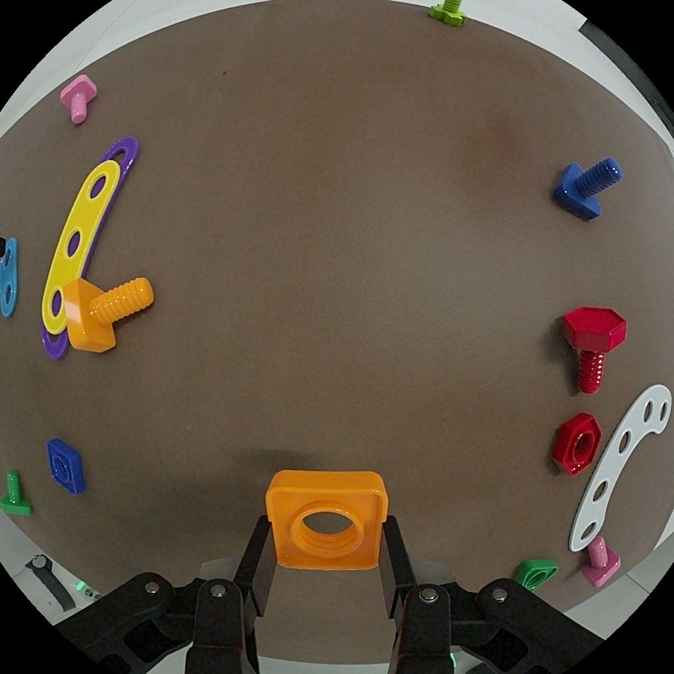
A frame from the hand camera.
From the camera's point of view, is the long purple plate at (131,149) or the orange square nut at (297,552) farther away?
long purple plate

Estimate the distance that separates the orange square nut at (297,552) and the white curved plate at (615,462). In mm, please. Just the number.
289

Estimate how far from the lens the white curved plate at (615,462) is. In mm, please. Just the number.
150

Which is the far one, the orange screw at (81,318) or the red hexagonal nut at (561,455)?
red hexagonal nut

